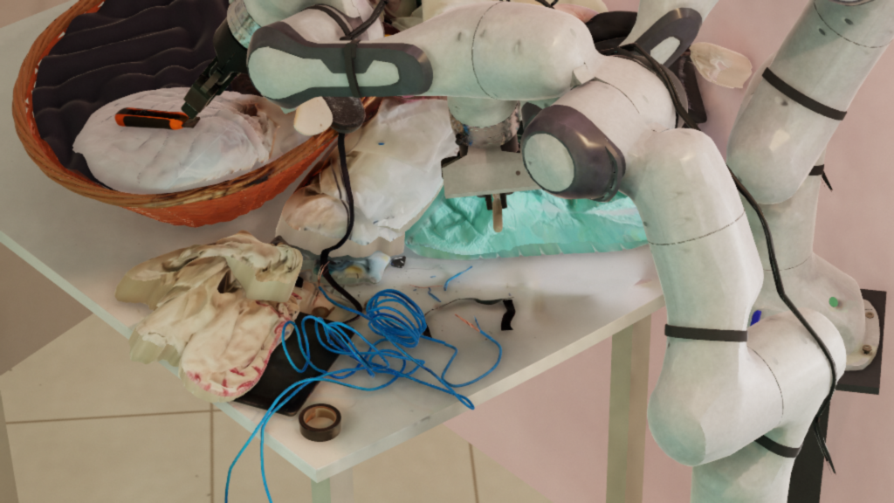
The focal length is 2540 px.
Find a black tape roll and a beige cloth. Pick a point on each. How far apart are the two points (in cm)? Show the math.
Black tape roll: at (334, 429), depth ≈ 324.5 cm
Beige cloth: at (223, 314), depth ≈ 337.1 cm
Difference across the image ≈ 21.0 cm
Depth difference = 337.1 - 324.5 = 12.6 cm
Straight-line distance = sqrt(difference across the image^2 + depth difference^2) = sqrt(21.0^2 + 12.6^2) = 24.5 cm
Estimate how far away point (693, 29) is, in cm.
295.9
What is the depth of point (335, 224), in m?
3.451
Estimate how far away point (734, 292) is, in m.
2.718
